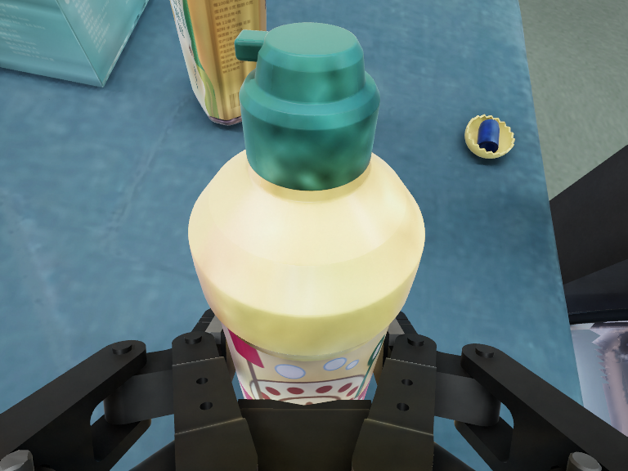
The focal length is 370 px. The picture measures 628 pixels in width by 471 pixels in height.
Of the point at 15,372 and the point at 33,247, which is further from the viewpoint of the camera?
the point at 33,247

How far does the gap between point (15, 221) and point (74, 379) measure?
26.8 centimetres

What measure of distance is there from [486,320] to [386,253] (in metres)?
0.258

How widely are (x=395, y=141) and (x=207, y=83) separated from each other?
0.589 ft

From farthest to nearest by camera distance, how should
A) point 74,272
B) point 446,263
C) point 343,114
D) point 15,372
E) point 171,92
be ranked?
point 171,92 > point 446,263 > point 74,272 > point 15,372 > point 343,114

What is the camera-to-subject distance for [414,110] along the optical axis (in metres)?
0.382

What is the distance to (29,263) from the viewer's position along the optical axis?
10.87 inches

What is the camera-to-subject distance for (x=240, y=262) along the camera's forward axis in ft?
0.254

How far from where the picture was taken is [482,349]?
0.105 meters

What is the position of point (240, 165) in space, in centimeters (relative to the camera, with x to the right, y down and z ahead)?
(-1.7, -1.6, 8.4)

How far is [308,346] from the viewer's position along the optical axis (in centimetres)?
8.5

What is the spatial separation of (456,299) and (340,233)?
10.13 inches

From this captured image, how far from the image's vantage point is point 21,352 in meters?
0.252

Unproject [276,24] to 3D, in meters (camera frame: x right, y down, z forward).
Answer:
(-0.041, -0.234, 0.412)

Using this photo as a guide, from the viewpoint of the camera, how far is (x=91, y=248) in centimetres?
28.6

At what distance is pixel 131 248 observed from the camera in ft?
0.949

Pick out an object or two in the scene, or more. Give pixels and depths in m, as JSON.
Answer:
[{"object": "yellow bottle", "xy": [315, 330], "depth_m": 0.080}]

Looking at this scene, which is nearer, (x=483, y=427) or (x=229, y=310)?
(x=229, y=310)
